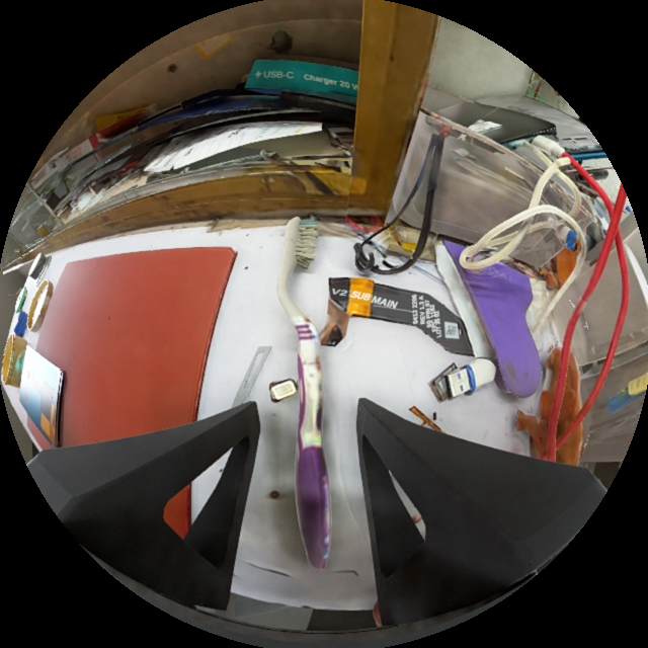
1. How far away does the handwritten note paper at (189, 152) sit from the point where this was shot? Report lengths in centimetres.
11.7 centimetres
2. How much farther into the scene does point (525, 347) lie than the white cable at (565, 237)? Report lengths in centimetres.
3.4 centimetres
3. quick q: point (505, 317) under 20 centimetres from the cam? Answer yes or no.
yes
